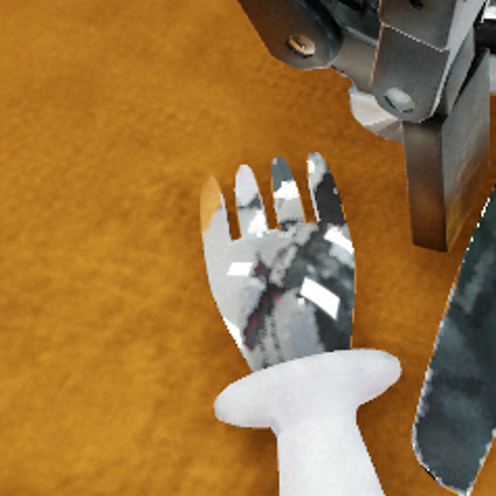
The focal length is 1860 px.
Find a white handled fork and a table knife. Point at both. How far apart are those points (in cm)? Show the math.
White handled fork: at (288, 315), depth ≈ 32.9 cm
Table knife: at (449, 432), depth ≈ 31.4 cm
Difference in the image plane ≈ 3.4 cm
Depth difference = 32.9 - 31.4 = 1.5 cm
Straight-line distance = sqrt(difference in the image plane^2 + depth difference^2) = sqrt(3.4^2 + 1.5^2) = 3.7 cm
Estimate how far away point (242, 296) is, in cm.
33.2
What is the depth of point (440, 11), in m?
0.288
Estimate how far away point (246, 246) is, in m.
0.337
